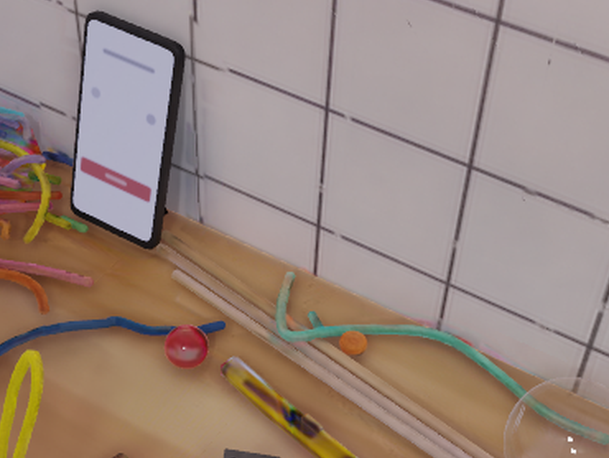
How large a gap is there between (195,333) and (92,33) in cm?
21.8

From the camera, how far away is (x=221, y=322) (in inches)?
29.15

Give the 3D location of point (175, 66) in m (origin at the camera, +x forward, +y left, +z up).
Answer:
(0.723, 0.085, 0.107)

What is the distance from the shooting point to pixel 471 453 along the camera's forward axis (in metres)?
0.670

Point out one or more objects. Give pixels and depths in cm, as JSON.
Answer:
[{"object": "phone", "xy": [148, 76], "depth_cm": 73.6}, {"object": "long pale rod", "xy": [420, 427], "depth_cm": 68.1}]

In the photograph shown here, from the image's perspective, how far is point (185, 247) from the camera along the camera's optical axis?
79.2cm

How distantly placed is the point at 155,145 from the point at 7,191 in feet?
0.461

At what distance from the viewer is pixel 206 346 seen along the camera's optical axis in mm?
709

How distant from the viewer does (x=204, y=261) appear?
0.783 metres

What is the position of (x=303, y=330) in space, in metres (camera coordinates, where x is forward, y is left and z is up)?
(0.738, 0.000, -0.069)

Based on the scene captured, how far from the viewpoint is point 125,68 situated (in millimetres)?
743

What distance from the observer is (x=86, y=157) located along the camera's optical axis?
792 millimetres

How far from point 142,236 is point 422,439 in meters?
0.259

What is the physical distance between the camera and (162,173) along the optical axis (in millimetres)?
763
